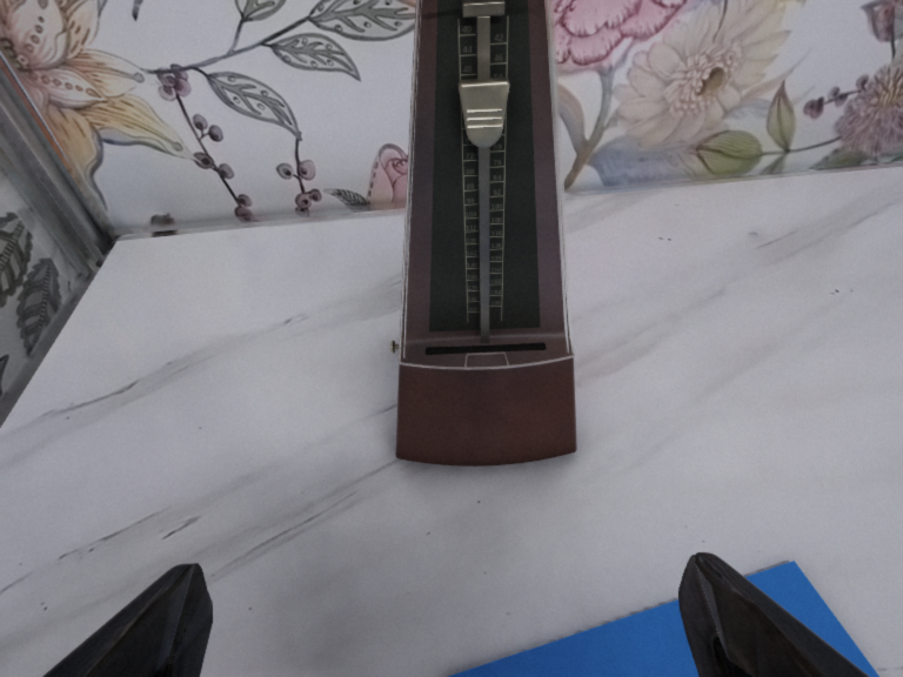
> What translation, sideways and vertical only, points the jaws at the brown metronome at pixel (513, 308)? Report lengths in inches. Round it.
1 inch right / 0 inches up.
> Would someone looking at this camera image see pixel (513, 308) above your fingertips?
Yes.
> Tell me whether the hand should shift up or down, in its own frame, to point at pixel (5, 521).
Shift down.
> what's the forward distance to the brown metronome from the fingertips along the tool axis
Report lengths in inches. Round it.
4 inches.
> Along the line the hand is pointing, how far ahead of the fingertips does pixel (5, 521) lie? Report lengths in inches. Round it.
5 inches.
